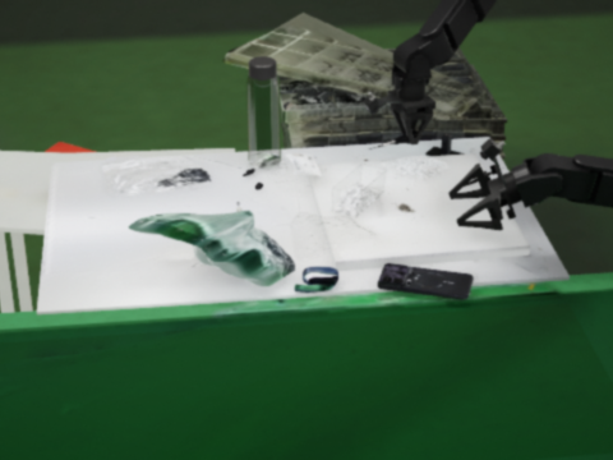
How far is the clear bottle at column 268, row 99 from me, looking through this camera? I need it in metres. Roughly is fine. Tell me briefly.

That's 2.8 metres.

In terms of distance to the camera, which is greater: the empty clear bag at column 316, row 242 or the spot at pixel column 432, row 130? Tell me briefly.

Looks like the spot at pixel column 432, row 130.

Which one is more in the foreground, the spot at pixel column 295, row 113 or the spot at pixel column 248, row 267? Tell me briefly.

I'd say the spot at pixel column 248, row 267.

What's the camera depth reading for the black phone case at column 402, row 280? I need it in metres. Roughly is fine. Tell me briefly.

Looks like 2.4 metres.

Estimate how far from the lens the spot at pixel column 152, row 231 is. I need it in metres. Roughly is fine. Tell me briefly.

About 2.4 metres.

